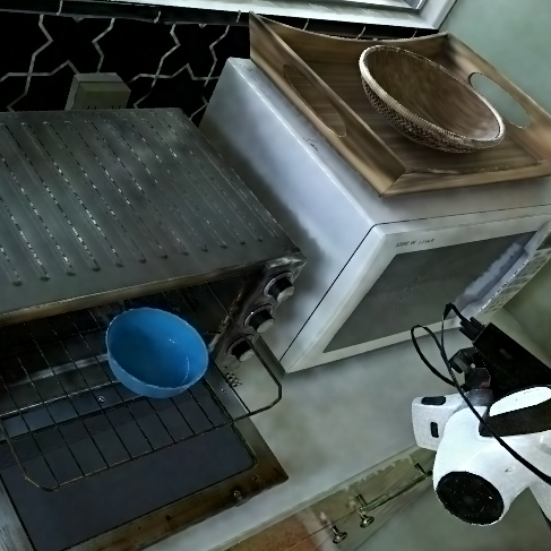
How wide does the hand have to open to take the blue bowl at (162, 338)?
Maybe 11.2 centimetres.
